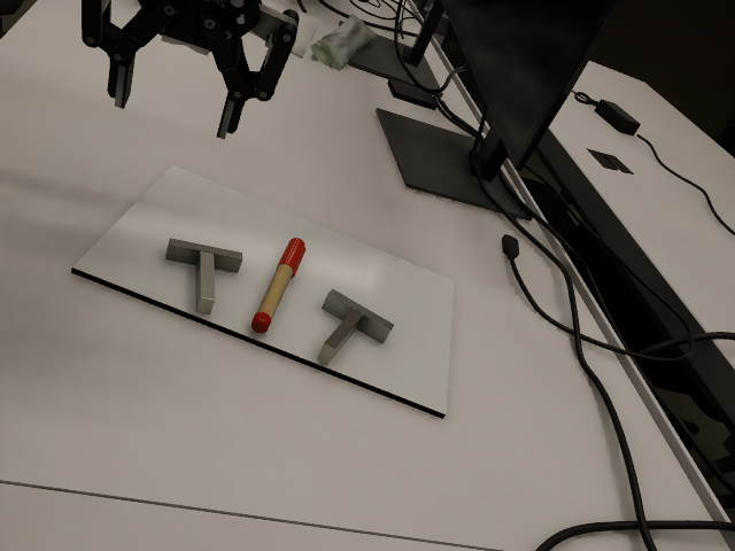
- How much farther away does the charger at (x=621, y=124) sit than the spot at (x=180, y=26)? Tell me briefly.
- 105.8 centimeters.
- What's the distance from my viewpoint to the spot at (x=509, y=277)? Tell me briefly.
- The spot at (x=509, y=277) sits about 77.8 centimeters away.
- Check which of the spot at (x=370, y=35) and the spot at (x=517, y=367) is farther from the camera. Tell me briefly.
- I'd go with the spot at (x=370, y=35).
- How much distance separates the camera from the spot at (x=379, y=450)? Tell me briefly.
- Depth: 49.1 centimeters.
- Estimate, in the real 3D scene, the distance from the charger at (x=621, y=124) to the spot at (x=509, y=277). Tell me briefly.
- They're about 89.8 centimeters apart.
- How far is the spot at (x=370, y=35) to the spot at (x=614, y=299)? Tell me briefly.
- My estimate is 69.1 centimeters.
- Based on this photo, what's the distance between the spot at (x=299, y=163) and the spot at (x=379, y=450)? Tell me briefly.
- Looks like 41.3 centimeters.
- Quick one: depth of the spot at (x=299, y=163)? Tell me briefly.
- It's 80.7 centimeters away.
